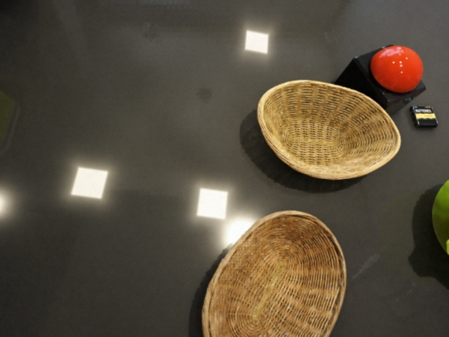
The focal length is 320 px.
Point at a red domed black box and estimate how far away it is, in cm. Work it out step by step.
Location: (389, 78)
Opposite edges: (355, 57), (420, 94)
Span in pixels = √((420 - 355)² + (94 - 57)²) = 75 px
Actual span ≈ 12.8 cm
Depth = focal length × actual span / span in pixels = 320 × 12.8 / 75 = 54.6 cm
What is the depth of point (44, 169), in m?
0.468
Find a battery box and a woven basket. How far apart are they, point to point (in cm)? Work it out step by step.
Battery box: pixel (424, 120), depth ≈ 60.1 cm
Woven basket: pixel (224, 282), depth ≈ 42.2 cm
Offset in the image plane ≈ 45.4 cm
Depth offset = 60.1 - 42.2 = 17.9 cm
Straight-line distance = √(offset in the image plane² + depth offset²) = √(45.4² + 17.9²) = 48.8 cm
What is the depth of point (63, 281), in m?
0.420
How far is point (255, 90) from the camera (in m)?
0.578
